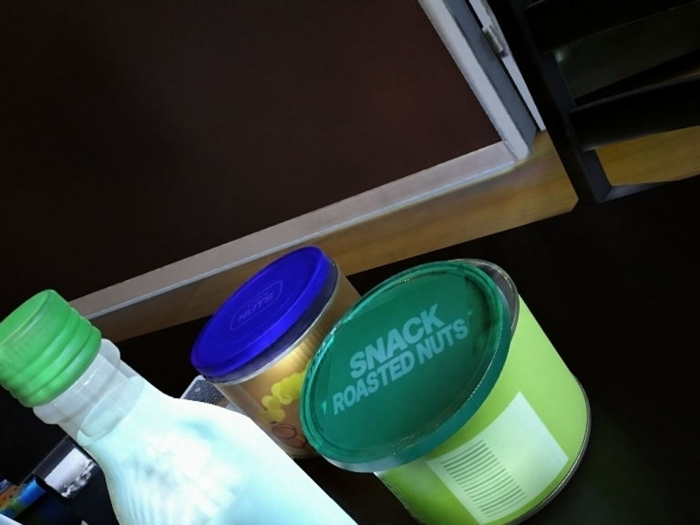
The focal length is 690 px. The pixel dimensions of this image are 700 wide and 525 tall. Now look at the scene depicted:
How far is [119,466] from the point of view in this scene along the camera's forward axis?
0.593 feet

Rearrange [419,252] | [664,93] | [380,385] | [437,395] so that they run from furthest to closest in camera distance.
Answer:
1. [419,252]
2. [664,93]
3. [380,385]
4. [437,395]

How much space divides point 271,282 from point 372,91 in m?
1.811

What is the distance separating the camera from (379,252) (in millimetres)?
2151

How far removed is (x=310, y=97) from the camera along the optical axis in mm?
2184

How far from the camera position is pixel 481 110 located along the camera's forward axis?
6.624 feet

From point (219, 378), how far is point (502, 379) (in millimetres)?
153

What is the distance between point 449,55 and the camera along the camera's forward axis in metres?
1.935

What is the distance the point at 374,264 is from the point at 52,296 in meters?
1.948

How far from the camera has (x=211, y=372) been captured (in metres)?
0.328

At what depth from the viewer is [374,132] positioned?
7.197 feet

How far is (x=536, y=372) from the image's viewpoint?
0.769 ft

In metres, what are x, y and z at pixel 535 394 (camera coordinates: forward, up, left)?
(0.233, -0.044, -0.062)

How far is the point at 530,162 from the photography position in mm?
2013

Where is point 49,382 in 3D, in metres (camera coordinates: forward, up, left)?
(0.167, -0.029, 0.073)

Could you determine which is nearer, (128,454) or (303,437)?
(128,454)

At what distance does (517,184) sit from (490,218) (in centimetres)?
14.1

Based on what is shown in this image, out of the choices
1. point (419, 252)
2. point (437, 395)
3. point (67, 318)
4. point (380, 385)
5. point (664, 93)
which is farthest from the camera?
point (419, 252)

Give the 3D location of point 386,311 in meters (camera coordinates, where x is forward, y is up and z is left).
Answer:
(0.268, -0.019, -0.014)

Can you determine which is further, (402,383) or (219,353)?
(219,353)

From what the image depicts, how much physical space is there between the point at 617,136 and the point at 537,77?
0.112 metres

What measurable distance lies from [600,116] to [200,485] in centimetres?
70.4

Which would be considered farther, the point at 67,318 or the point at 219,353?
the point at 219,353
